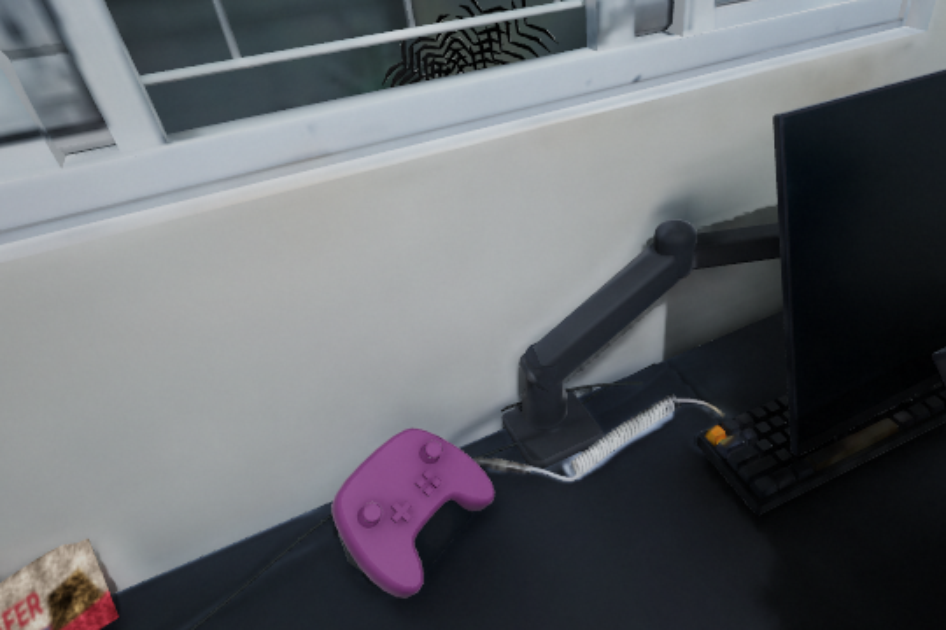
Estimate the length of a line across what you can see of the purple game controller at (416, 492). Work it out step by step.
Real span ≈ 13.9 cm
Opposite edges: (357, 564), (455, 446)
Span in the image = √((455 − 357)² + (564 − 446)²) = 153 px
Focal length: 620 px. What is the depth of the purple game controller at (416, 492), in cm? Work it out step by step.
Depth = focal length × real span ÷ span in the image = 620 × 13.9 ÷ 153 = 56.3 cm
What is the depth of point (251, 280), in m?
0.506
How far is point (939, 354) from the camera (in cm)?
34.7
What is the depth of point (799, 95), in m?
0.684
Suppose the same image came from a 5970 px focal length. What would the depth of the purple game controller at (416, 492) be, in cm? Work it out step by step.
Depth = focal length × real span ÷ span in the image = 5970 × 13.9 ÷ 153 = 542.4 cm
